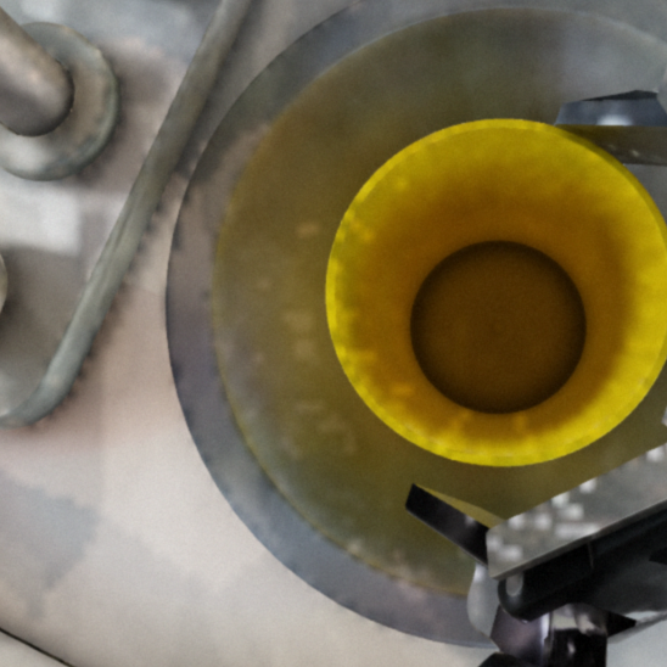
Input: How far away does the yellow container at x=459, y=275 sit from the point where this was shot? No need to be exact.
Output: 33 cm
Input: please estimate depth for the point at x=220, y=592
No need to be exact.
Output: 27 cm
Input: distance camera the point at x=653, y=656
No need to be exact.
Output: 25 cm
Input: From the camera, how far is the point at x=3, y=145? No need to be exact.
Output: 26 cm
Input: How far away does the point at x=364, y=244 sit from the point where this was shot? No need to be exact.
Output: 27 cm
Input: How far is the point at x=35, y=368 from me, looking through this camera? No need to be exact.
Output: 26 cm
